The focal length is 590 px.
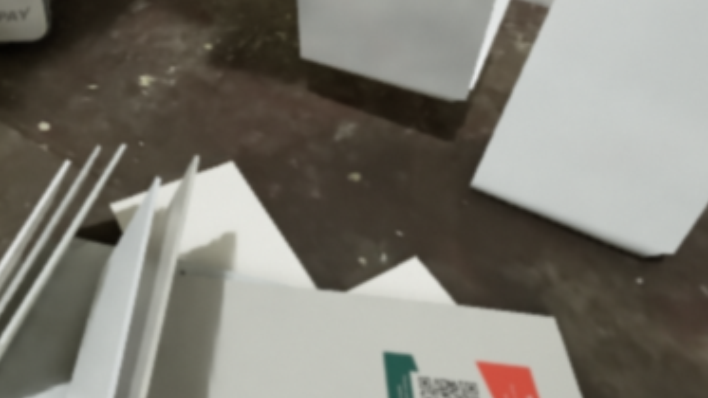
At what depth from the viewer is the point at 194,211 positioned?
336 mm

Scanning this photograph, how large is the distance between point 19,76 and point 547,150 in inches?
13.64

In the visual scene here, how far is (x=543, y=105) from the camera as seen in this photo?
336mm

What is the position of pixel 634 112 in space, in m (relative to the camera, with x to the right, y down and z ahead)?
(0.133, -0.045, 0.324)

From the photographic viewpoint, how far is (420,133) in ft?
1.303

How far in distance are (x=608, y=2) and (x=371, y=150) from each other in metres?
0.150

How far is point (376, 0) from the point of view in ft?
0.982

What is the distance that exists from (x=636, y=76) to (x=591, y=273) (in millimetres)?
106

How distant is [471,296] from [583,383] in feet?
0.195

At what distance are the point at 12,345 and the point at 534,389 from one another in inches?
9.27

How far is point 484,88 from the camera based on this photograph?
427 millimetres

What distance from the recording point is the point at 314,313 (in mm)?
295

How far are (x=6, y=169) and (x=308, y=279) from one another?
20.1 centimetres

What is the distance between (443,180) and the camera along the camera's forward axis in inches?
14.88

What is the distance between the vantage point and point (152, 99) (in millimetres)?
386

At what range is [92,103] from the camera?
1.239ft

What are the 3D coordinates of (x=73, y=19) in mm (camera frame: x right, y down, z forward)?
(-221, -140, 422)

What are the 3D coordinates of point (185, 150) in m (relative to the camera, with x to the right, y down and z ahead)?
(-0.108, -0.031, 0.366)
